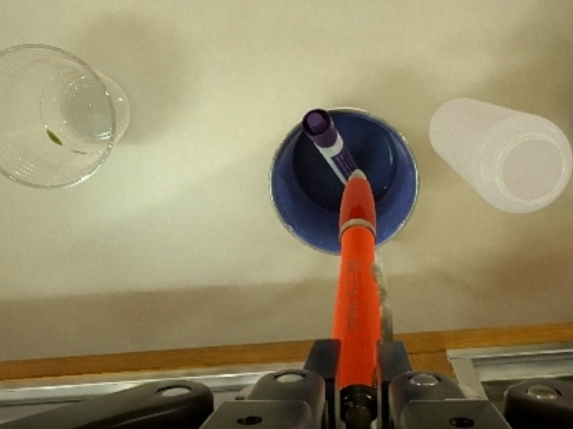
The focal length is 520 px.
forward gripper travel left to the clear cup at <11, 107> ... 0.220 meters
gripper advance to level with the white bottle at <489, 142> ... 0.123 meters
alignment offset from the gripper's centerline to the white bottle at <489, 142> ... right: 0.067 meters and up: 0.080 meters
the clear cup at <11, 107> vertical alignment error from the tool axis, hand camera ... up: 0.119 meters
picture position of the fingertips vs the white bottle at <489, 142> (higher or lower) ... lower
